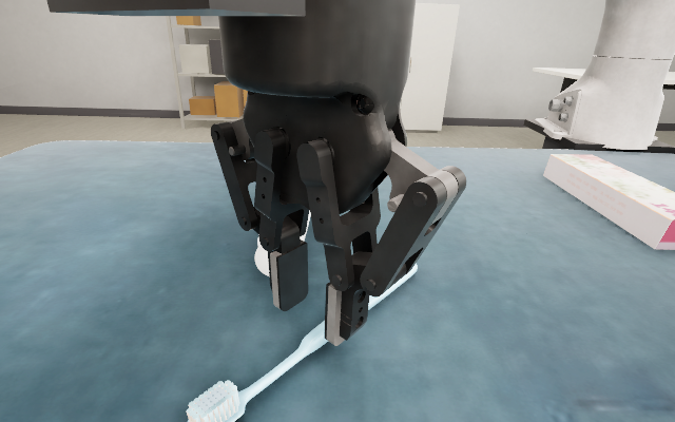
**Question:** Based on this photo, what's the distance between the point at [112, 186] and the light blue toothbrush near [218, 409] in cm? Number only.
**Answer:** 35.7

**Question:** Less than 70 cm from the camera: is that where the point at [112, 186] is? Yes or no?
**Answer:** Yes.

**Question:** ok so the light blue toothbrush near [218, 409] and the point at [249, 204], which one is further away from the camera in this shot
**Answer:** point at [249, 204]

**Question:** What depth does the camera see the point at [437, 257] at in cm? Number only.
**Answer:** 31.5

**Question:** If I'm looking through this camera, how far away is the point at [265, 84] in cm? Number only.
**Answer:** 12.8

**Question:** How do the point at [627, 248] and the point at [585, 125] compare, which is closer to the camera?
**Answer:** point at [627, 248]

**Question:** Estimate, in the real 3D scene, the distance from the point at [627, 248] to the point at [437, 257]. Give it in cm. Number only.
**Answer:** 17.9

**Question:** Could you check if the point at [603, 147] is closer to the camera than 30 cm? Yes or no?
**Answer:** No.

